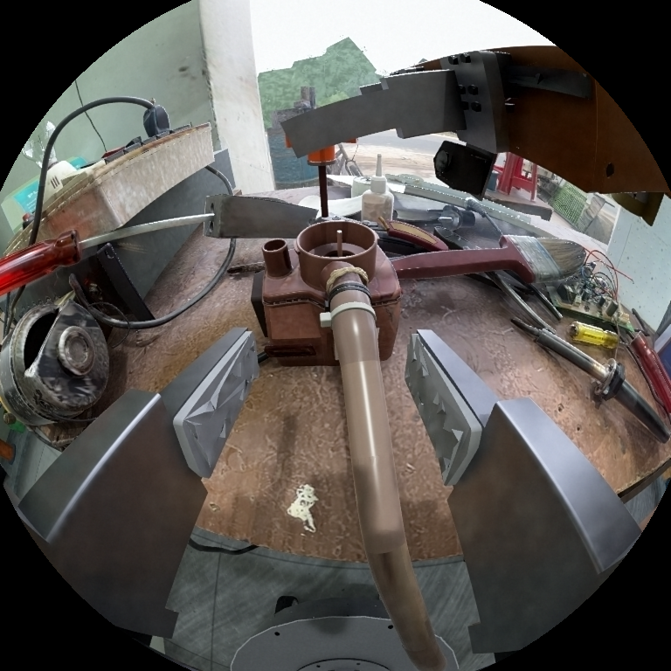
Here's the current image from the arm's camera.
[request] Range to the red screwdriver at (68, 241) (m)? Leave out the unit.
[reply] 0.095
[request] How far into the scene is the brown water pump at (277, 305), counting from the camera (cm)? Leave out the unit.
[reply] 13.6
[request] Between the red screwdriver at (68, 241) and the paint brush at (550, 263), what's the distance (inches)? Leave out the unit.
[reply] 16.1
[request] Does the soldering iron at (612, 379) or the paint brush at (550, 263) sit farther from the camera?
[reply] paint brush
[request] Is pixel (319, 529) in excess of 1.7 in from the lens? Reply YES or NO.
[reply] YES
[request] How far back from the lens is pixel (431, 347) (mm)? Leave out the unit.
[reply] 57
